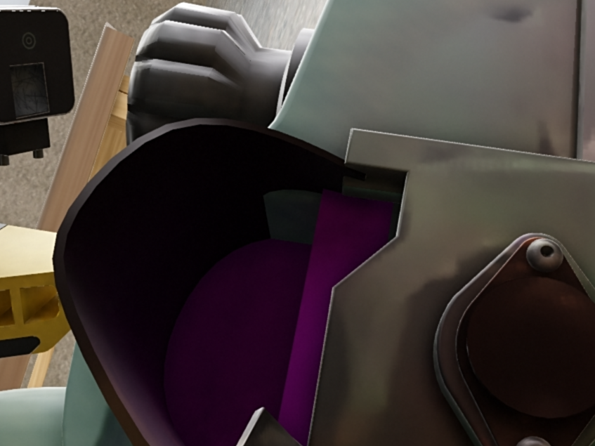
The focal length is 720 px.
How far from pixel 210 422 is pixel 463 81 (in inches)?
3.52

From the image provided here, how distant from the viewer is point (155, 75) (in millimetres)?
172

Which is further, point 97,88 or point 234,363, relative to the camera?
point 97,88

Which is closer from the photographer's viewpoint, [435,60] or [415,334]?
[415,334]

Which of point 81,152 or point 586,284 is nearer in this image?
point 586,284

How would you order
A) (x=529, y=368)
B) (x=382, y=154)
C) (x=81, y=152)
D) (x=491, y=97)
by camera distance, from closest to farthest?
1. (x=529, y=368)
2. (x=382, y=154)
3. (x=491, y=97)
4. (x=81, y=152)

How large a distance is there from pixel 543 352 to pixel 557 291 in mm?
10

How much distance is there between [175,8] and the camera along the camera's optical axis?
0.18 meters

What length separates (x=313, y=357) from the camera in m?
0.13

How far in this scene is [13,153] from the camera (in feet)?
0.93

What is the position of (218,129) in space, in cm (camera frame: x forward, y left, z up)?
(12.4, 1.3, 1.6)

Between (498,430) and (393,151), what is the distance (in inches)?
2.11

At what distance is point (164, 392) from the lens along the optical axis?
14.8cm

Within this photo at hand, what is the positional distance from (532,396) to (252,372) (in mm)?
64

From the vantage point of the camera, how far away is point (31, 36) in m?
0.27

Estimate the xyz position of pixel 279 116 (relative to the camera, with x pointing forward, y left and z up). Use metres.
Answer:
(0.153, 0.004, 0.022)

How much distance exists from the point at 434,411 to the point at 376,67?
0.08 m

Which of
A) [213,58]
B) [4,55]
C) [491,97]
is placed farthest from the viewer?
[4,55]

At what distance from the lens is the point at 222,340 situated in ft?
0.51

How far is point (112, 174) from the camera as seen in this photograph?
0.351 feet

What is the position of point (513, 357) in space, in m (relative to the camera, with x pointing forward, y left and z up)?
(0.106, -0.032, -0.020)

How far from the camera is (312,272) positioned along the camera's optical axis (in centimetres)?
13.4

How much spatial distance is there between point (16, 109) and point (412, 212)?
0.694 ft
